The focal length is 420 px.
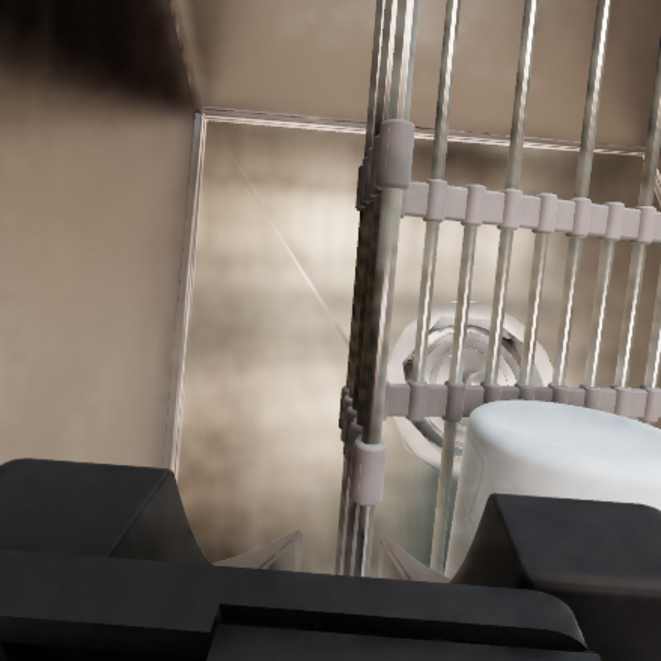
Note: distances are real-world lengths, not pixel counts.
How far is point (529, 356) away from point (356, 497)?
111 mm

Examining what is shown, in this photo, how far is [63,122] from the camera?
0.116 meters

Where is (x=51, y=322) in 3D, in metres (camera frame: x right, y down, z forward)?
(-0.071, -0.003, 0.114)

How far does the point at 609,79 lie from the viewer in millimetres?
257

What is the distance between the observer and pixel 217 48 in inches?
9.35

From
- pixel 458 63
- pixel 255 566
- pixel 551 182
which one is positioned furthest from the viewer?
pixel 551 182

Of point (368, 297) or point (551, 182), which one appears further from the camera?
point (551, 182)

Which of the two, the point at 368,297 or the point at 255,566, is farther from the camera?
the point at 368,297

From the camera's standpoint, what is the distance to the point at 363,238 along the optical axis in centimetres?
14.4

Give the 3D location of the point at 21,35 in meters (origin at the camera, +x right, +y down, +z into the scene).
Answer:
(-0.070, -0.068, 0.096)

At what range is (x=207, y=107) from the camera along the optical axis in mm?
278

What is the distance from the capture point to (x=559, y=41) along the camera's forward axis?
0.231m

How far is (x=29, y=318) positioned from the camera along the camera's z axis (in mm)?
104

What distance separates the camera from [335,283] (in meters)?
0.258

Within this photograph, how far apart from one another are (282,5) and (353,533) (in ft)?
0.819

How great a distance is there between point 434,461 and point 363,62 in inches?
9.43

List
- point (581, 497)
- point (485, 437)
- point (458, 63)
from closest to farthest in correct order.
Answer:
point (581, 497), point (485, 437), point (458, 63)

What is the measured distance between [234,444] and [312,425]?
0.041 metres

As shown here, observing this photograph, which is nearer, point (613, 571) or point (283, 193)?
point (613, 571)

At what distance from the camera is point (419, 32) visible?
0.744 feet

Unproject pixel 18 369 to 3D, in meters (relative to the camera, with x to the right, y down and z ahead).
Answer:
(-0.070, 0.008, 0.101)

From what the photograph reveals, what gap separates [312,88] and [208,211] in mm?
105

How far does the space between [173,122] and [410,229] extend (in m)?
0.153
